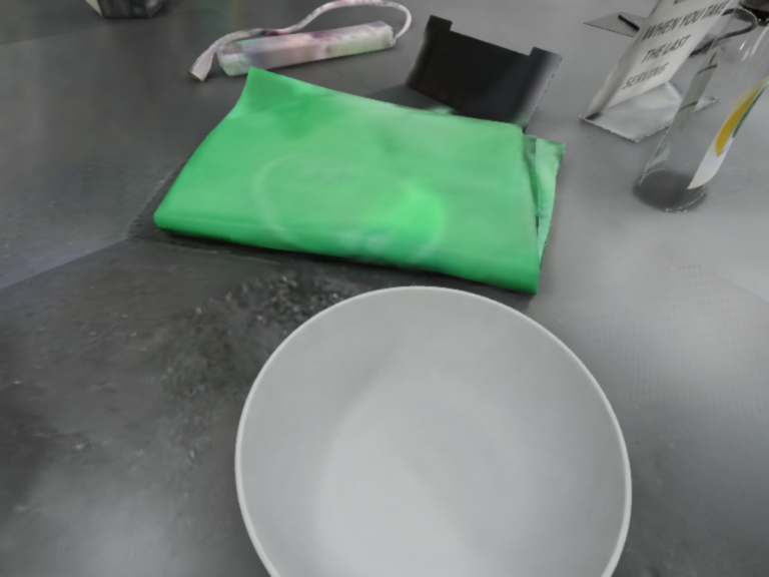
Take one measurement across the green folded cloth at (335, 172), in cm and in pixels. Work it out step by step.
Actual size ≈ 33.9 cm
Opposite edges: (198, 147), (551, 213)
Apparent size = √((551 − 198)² + (213 − 147)²) = 359 px
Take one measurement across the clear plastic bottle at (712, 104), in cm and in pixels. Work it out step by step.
Actual size ≈ 5.7 cm
Opposite edges: (687, 90), (743, 122)
Apparent size = √((743 − 687)² + (122 − 90)²) = 64 px
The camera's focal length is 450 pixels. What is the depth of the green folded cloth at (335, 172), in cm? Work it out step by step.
Distance = focal length × actual size ÷ apparent size = 450 × 33.9 ÷ 359 = 42.5 cm
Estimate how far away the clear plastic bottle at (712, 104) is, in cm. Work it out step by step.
Distance = focal length × actual size ÷ apparent size = 450 × 5.7 ÷ 64 = 40.1 cm
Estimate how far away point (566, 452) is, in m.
0.231
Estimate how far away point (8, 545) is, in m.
0.226
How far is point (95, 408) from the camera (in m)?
0.278
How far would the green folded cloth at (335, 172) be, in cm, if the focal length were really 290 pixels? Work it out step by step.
Distance = focal length × actual size ÷ apparent size = 290 × 33.9 ÷ 359 = 27.4 cm
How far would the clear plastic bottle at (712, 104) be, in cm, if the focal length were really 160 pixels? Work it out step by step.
Distance = focal length × actual size ÷ apparent size = 160 × 5.7 ÷ 64 = 14.2 cm
